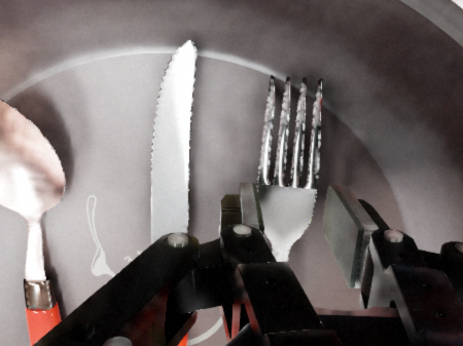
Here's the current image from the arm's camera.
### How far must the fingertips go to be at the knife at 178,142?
5.1 cm

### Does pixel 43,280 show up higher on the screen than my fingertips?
No

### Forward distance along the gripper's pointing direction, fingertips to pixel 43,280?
1.1 cm

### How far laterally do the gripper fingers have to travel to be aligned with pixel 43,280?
Left: 10.6 cm

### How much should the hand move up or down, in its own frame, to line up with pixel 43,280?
Down: 4.1 cm

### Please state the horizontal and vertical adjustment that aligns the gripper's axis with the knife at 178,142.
Left: 4.4 cm, up: 2.3 cm

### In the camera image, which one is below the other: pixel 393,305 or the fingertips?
Pixel 393,305

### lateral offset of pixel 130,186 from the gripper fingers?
Left: 6.6 cm

